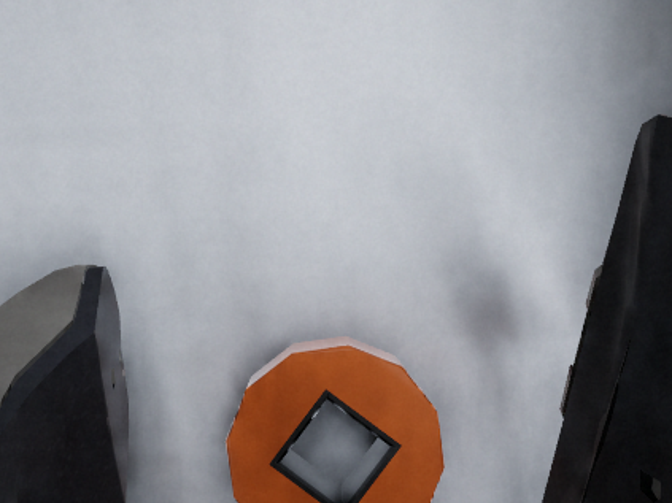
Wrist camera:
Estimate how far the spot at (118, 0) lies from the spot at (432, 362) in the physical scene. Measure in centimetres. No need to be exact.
6 cm

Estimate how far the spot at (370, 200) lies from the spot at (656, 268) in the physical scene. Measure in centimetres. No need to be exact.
4 cm

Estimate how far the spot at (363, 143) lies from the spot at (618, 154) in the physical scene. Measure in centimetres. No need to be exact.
3 cm

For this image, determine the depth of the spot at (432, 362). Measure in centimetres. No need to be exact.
9 cm

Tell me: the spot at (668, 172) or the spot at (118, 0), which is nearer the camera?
The spot at (668, 172)

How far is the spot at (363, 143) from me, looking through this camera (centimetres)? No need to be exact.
9 cm

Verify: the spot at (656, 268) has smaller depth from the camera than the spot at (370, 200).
Yes

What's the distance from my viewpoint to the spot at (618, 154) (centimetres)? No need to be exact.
9 cm

